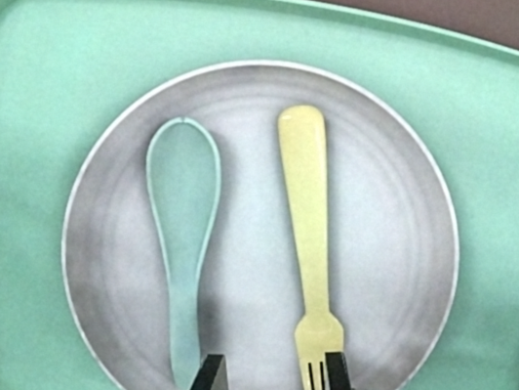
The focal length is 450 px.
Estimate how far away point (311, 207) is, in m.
0.216
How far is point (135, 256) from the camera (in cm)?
22.6
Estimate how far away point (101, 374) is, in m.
0.241
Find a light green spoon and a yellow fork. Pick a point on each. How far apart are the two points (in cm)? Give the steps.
Light green spoon: at (197, 179), depth: about 21.8 cm
Yellow fork: at (300, 162), depth: about 21.3 cm
Difference across the image: about 5.2 cm
Depth difference = 21.8 - 21.3 = 0.5 cm
Distance = sqrt(difference across the image^2 + depth difference^2) = sqrt(5.2^2 + 0.5^2) = 5.2 cm
